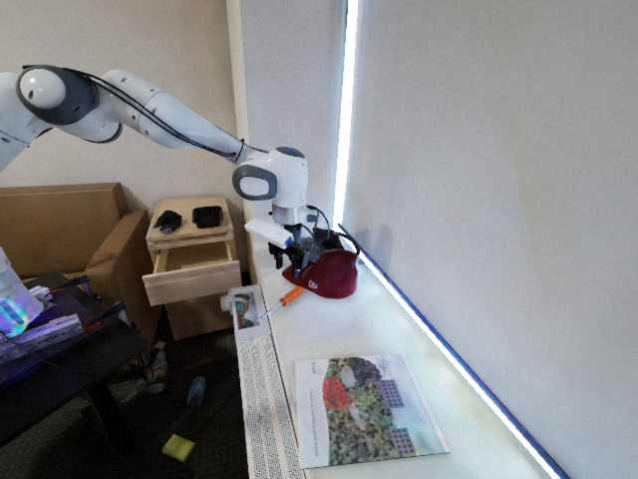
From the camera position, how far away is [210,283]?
1.248m

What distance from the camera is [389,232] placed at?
899 mm

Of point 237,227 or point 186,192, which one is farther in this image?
point 237,227

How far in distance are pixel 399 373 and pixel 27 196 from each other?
75.23 inches

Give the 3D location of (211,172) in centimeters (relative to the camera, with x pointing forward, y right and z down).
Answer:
(176.4, -68.8, -43.2)

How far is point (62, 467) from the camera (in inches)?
43.11

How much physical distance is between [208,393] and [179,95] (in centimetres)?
160.3

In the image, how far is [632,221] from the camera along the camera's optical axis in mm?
344

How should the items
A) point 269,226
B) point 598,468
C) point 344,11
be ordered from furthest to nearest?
1. point 344,11
2. point 269,226
3. point 598,468

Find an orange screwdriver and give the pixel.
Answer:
(286, 298)

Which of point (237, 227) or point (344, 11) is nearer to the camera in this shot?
point (344, 11)

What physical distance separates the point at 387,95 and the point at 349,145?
1.047 ft

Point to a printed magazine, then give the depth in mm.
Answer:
[342,396], 592 mm

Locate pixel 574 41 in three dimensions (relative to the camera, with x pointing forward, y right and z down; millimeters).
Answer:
(381, 355, -275)

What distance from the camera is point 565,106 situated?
15.70 inches

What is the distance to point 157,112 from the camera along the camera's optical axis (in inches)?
22.81

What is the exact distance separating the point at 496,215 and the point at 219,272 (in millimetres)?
1087

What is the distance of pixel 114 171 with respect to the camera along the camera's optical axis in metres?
1.595

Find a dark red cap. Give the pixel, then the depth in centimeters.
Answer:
[328, 267], 88.8 centimeters

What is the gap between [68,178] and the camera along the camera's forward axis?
154.2 cm
